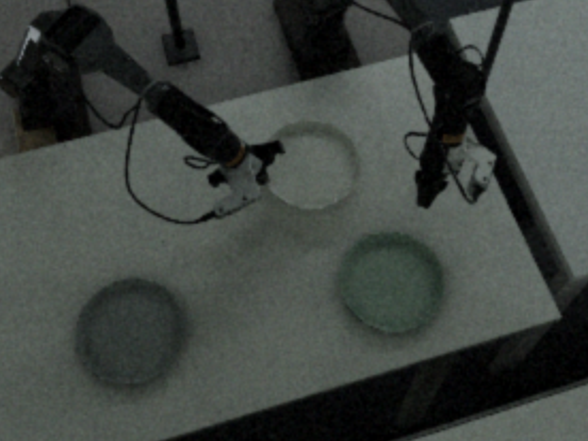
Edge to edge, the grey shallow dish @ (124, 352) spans 0.18 m.
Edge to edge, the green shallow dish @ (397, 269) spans 0.19 m.
